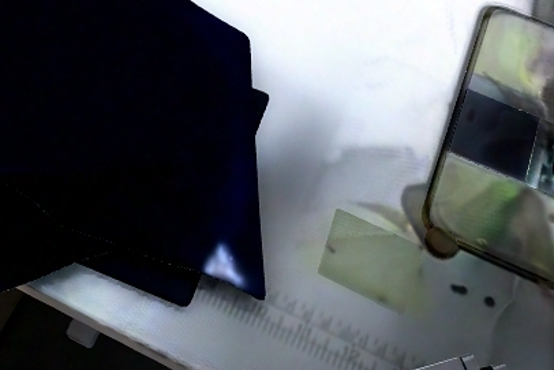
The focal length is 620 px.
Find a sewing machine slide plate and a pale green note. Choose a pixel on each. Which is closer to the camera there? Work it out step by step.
Sewing machine slide plate: at (502, 142), depth ≈ 37.3 cm
Pale green note: at (375, 277), depth ≈ 33.3 cm
Depths: 33.3 < 37.3
Answer: pale green note
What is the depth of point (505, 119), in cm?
38.0
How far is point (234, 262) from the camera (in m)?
0.317
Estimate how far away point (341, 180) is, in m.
0.358
